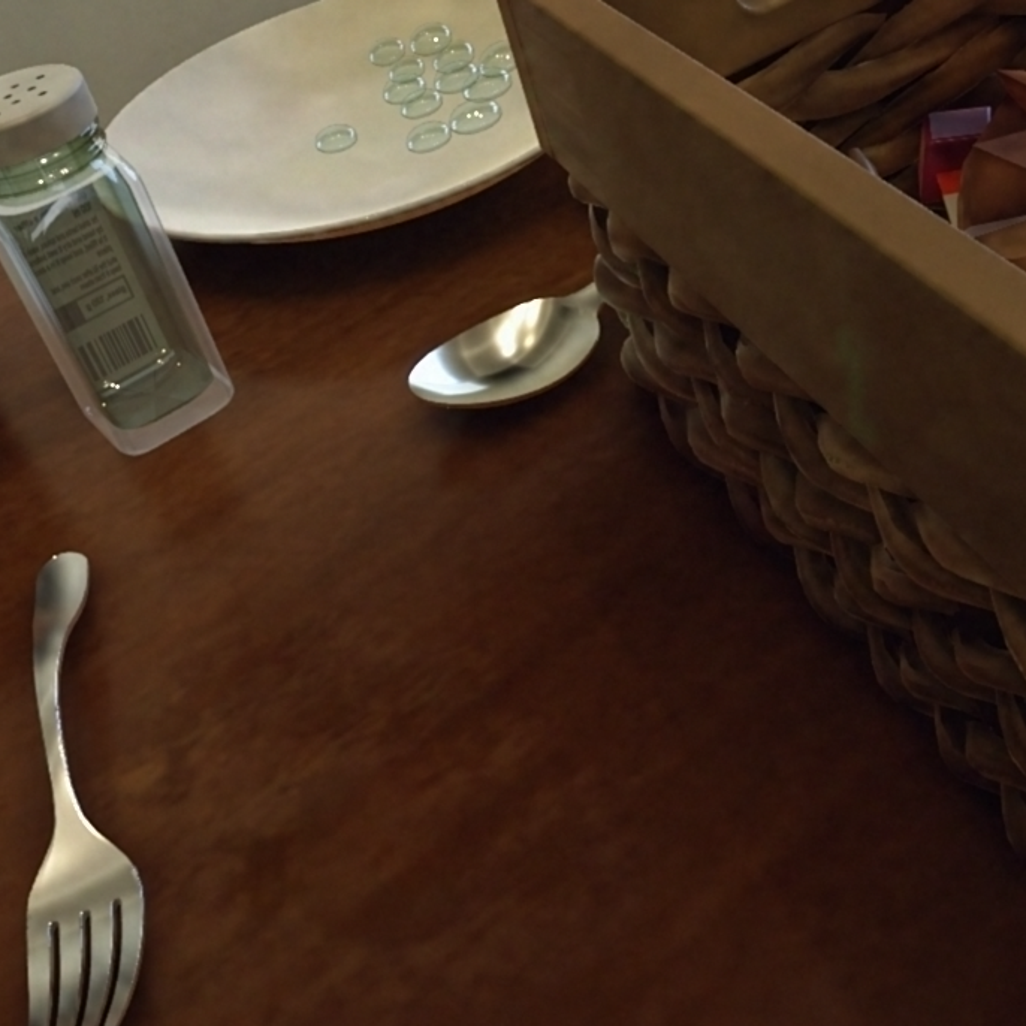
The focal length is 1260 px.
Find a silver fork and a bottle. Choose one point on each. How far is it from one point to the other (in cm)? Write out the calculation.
Silver fork: pixel (100, 884), depth ≈ 27.0 cm
Bottle: pixel (83, 257), depth ≈ 34.7 cm
Difference in the image plane ≈ 15.6 cm
Depth difference = 34.7 − 27.0 = 7.7 cm
Distance = √(difference in the image plane² + depth difference²) = √(15.6² + 7.7²) = 17.4 cm
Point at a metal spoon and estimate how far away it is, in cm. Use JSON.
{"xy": [482, 379], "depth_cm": 37.4}
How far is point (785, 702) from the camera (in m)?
0.270
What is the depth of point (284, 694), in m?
0.304
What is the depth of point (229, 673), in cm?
31.3
